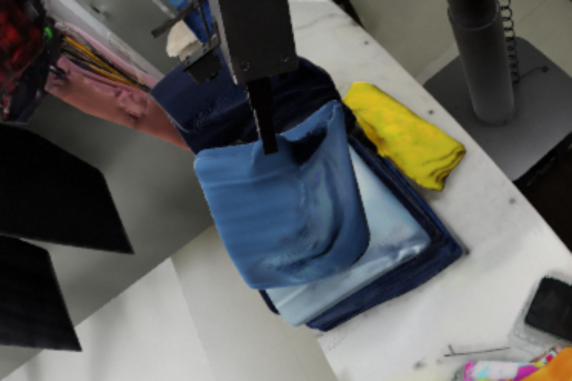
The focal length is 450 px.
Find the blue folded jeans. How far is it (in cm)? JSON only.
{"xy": [280, 192], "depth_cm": 42.4}
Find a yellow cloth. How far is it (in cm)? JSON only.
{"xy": [414, 134], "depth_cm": 74.1}
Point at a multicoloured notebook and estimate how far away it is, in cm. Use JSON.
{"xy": [485, 375], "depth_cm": 52.5}
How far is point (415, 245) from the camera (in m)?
0.510
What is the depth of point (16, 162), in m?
1.394
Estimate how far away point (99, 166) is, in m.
1.870
